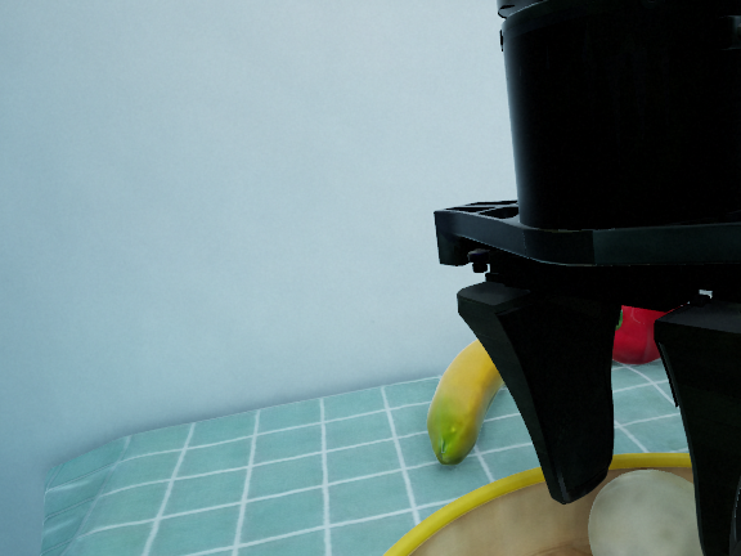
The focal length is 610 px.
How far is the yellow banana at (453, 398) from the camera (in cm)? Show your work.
Real size ≈ 3.6 cm
Opposite edges: (436, 390), (485, 415)
Size in pixels = √((485 − 436)² + (415 − 390)²) = 55 px
Depth = focal length × real size ÷ size in pixels = 610 × 3.6 ÷ 55 = 39.9 cm
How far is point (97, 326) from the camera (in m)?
0.436
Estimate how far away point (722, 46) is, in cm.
11.9
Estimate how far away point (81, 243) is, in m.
0.421
